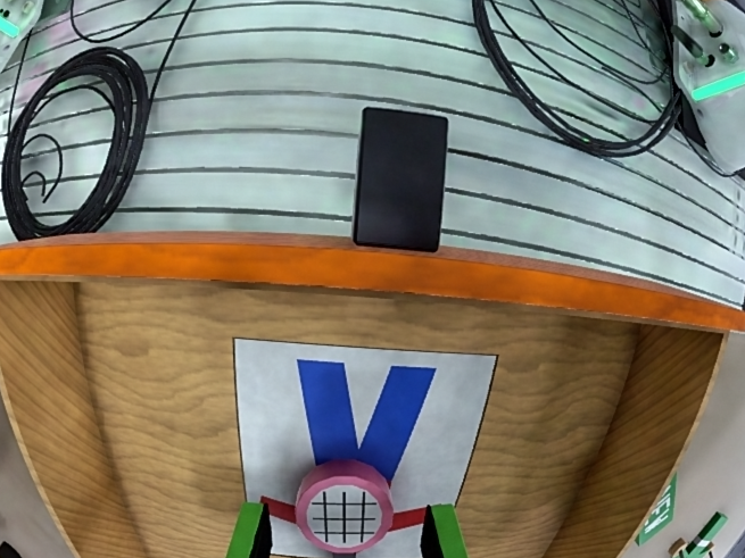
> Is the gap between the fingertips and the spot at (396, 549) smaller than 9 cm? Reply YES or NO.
YES.
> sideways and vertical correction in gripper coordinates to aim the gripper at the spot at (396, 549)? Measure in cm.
right by 2, down by 3
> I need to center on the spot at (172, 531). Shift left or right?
left
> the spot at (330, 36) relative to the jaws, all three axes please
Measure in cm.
left by 1, up by 24, forward by 17
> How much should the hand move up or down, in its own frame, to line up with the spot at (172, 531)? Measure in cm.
down by 3
